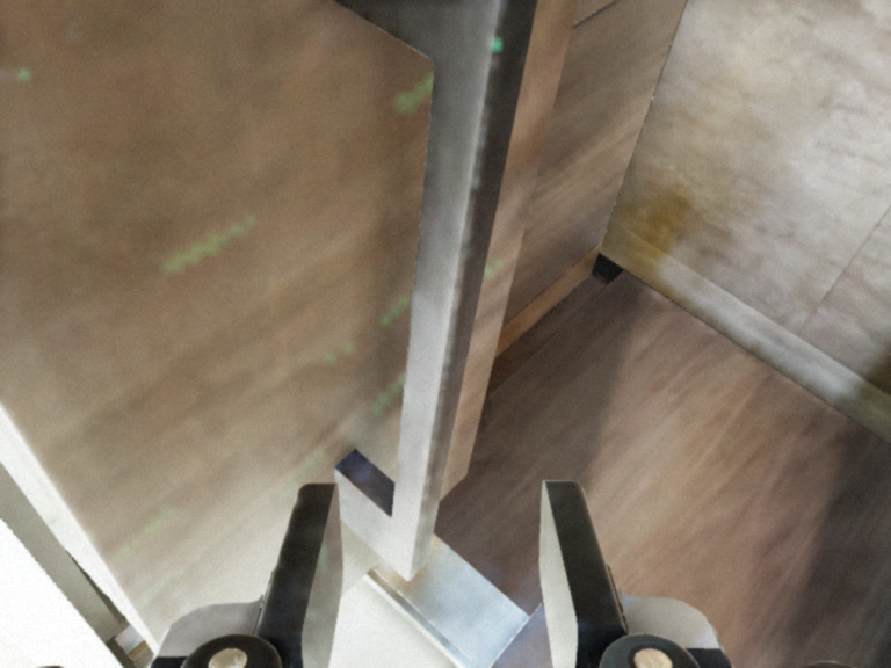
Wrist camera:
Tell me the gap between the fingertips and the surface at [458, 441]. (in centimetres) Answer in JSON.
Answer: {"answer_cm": 18.9}
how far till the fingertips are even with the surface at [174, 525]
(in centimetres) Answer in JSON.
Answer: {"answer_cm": 3.9}
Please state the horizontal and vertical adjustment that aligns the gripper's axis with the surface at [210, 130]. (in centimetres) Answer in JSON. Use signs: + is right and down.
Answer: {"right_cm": -3.5, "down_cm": -6.7}
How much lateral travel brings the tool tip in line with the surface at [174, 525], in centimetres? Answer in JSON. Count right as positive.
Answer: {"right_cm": -6.3}
